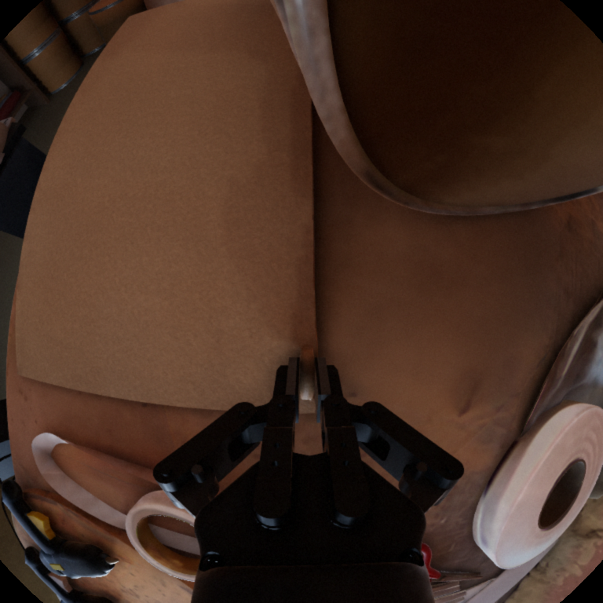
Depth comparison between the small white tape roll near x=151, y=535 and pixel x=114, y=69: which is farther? Pixel x=114, y=69
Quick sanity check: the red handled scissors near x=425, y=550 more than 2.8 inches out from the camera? Yep
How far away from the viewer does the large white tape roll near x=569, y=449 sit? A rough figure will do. 6 inches
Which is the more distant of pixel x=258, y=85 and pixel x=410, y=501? Pixel x=258, y=85
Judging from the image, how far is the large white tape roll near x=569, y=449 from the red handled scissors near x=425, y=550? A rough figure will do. 7 inches
